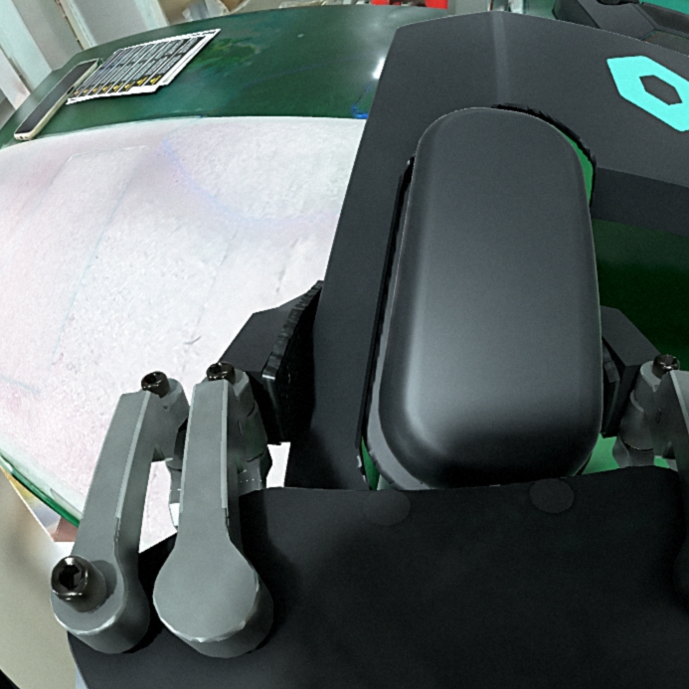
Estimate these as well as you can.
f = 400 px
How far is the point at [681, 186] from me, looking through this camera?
The camera is 0.074 m from the point at [681, 186].
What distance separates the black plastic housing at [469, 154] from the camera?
Roughly 0.081 m.
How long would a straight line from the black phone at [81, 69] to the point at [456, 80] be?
Just about 0.687 m.
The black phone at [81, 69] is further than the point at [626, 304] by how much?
My estimate is 0.256 m.
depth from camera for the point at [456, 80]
About 0.105 m.
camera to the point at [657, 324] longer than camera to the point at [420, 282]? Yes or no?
yes
